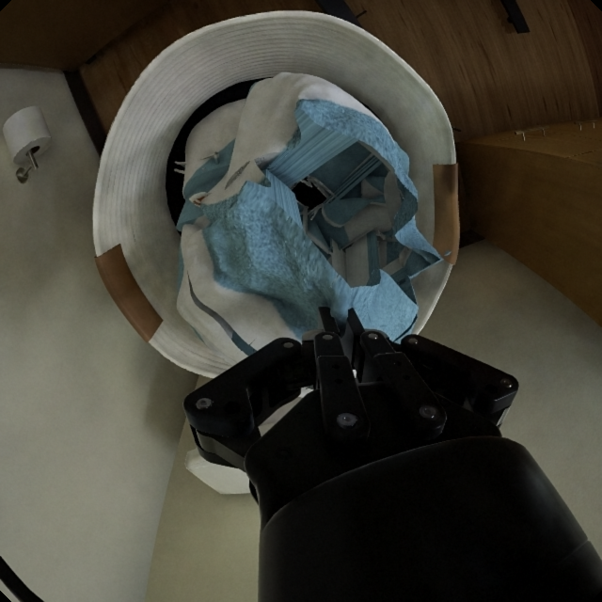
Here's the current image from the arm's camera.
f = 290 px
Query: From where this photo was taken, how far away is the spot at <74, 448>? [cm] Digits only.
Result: 41.9
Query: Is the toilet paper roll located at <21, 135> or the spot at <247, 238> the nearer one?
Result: spot at <247, 238>
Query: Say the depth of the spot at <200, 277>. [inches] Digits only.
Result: 7.9
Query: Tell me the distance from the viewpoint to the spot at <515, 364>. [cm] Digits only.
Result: 52.2
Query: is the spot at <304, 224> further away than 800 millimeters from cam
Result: No.
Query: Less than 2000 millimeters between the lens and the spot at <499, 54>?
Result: Yes.
